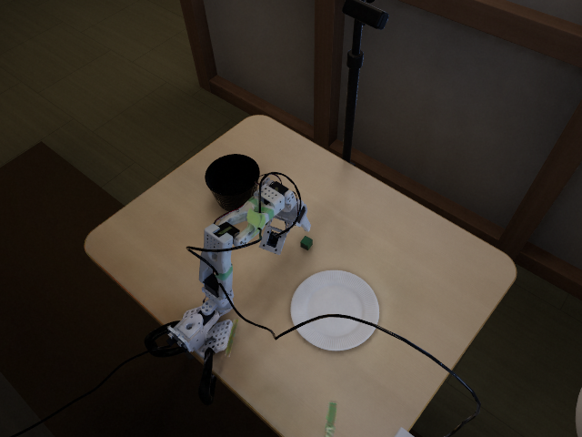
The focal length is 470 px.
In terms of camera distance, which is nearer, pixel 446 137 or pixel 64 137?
pixel 446 137

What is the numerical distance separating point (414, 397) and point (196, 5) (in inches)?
77.00

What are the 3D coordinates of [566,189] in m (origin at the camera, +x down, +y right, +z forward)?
(-0.096, 0.925, 1.561)

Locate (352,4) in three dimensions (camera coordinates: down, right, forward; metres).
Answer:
(-0.350, 0.100, 0.761)

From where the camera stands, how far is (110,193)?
2.137m

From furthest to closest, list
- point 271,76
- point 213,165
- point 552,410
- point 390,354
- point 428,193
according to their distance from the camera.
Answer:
point 271,76 → point 428,193 → point 552,410 → point 213,165 → point 390,354

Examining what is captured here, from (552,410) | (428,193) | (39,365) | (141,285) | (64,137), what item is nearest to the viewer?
(141,285)

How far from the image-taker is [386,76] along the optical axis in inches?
68.90

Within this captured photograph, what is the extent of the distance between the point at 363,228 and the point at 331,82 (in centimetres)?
96.9

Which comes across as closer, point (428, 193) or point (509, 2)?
point (509, 2)

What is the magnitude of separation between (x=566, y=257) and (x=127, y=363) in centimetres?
166.0

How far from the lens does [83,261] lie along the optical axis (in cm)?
192.2

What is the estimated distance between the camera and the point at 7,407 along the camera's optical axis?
53.13 inches

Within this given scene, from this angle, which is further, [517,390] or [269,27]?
[269,27]

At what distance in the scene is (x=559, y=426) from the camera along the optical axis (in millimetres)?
1496

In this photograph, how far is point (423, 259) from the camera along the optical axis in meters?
1.026

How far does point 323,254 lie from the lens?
3.417 feet

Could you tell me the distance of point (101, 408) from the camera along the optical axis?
1.577m

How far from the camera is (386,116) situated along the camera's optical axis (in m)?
1.889

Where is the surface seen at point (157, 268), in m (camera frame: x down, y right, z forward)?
(0.110, -0.295, 1.035)

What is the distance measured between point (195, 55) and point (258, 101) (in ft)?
1.341

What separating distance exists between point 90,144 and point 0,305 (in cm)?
88.1

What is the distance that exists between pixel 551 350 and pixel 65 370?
1.718 metres
